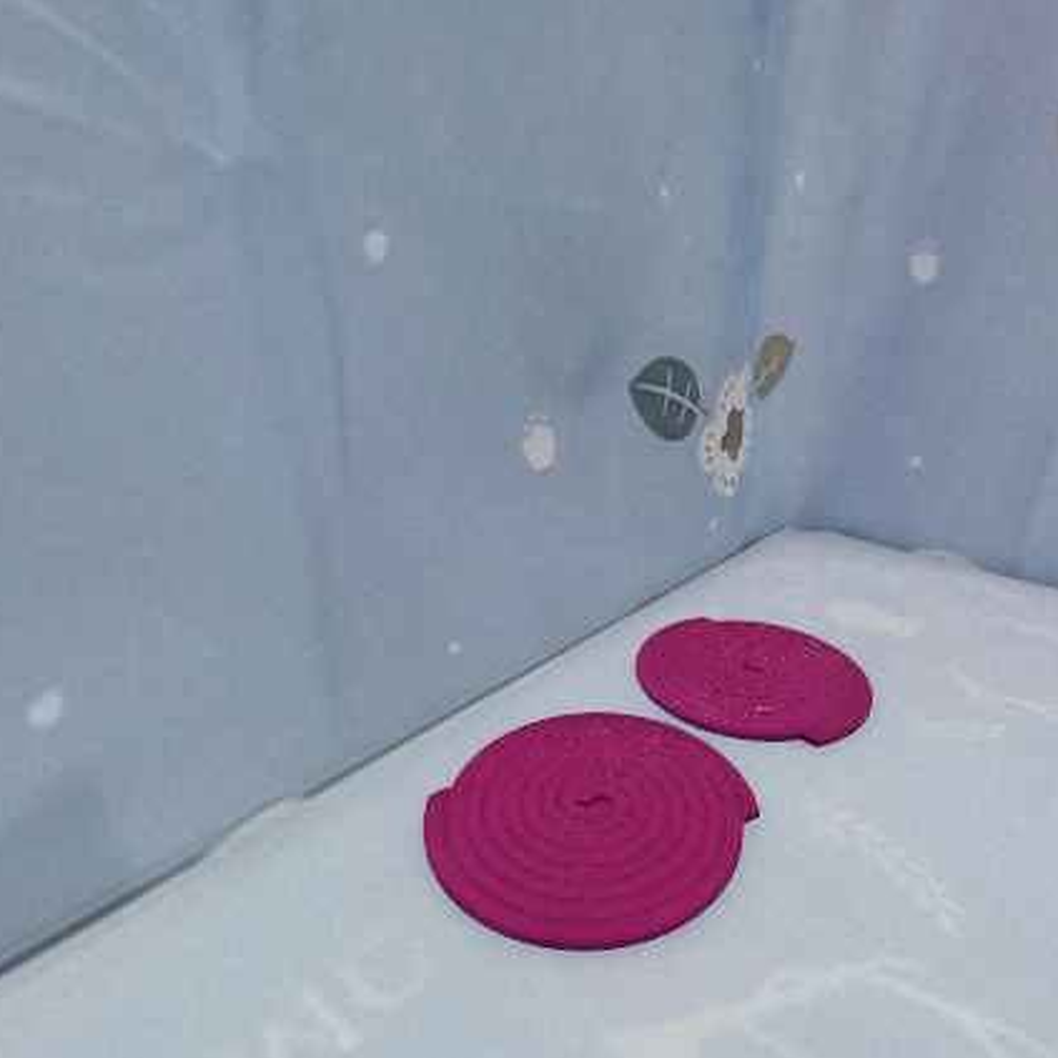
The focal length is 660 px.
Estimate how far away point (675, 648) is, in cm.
37.6
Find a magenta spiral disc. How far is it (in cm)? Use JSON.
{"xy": [673, 828], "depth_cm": 24.8}
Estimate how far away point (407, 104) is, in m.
0.21
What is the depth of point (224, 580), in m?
0.21
